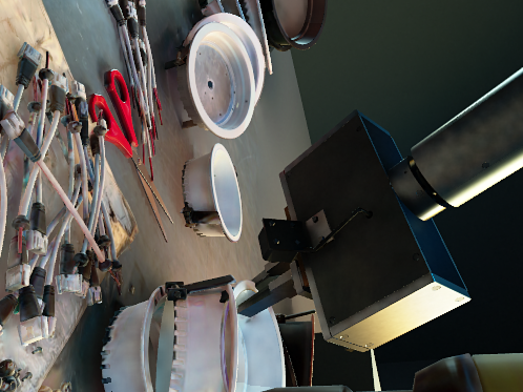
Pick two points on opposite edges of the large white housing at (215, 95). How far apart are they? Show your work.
Real size ≈ 13.7 cm
Endpoints: (197, 29), (228, 138)
Size in the image = √((228 − 197)² + (138 − 29)²) = 113 px
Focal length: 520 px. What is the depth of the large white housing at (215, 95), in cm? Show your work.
Depth = focal length × real size ÷ size in the image = 520 × 13.7 ÷ 113 = 63.0 cm
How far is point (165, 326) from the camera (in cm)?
41.6
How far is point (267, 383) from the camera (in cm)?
44.7
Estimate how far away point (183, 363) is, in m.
0.356
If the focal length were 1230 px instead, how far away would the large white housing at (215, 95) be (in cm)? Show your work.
Depth = focal length × real size ÷ size in the image = 1230 × 13.7 ÷ 113 = 149.1 cm
